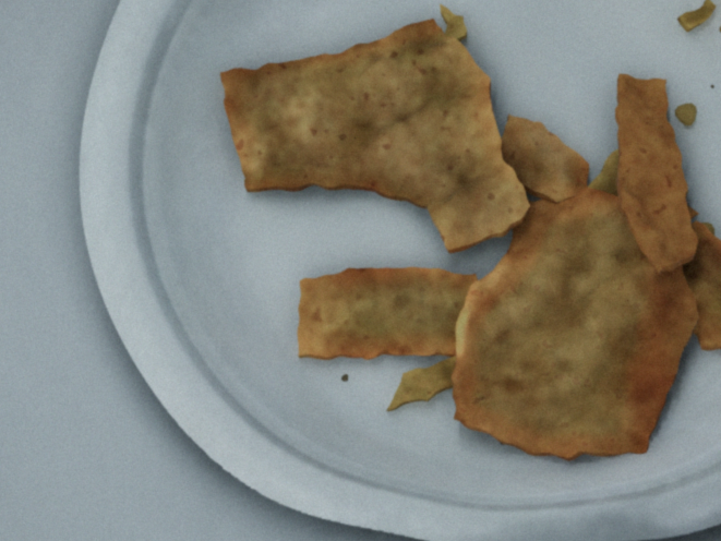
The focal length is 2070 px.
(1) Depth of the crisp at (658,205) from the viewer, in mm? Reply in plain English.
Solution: It's about 360 millimeters away.
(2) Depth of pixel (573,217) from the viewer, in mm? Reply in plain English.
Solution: It's about 364 millimeters away.
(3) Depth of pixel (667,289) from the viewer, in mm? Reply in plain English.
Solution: It's about 358 millimeters away.
